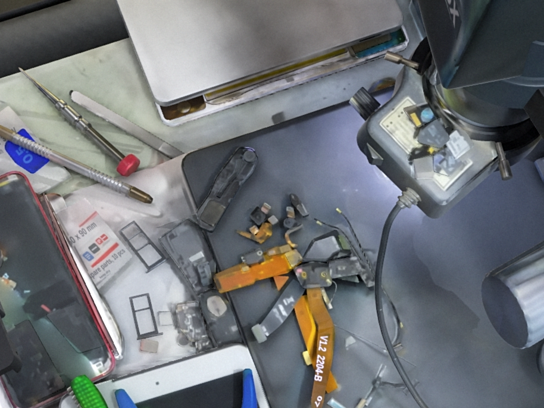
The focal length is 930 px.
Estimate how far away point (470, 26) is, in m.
0.413
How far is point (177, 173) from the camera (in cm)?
70.6
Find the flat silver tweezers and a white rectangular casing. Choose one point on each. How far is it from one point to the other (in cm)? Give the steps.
Flat silver tweezers: pixel (111, 118), depth: about 72.3 cm
White rectangular casing: pixel (169, 118), depth: about 72.1 cm
Offset in the image plane: about 4.5 cm
Depth offset = 72.3 - 72.1 = 0.2 cm
Total distance = sqrt(offset in the image plane^2 + depth offset^2) = sqrt(4.5^2 + 0.2^2) = 4.5 cm
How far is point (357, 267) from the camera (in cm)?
65.5
